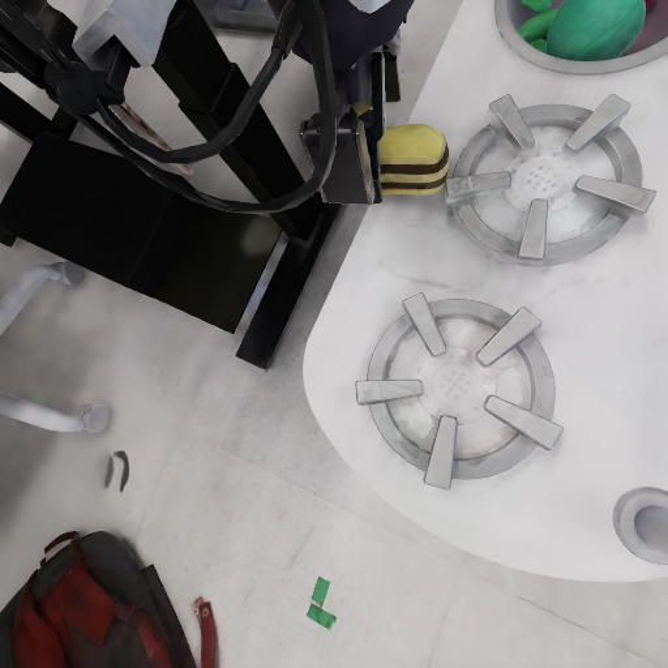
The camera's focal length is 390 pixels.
the surface at 318,247 distance to camera ... 82 centimetres
range to the surface at 662,463 ... 25 centimetres
depth at the surface at 540,527 ... 26 centimetres
distance camera to the surface at 339,406 ... 32 centimetres
the surface at 129,189 z-depth ... 85 centimetres
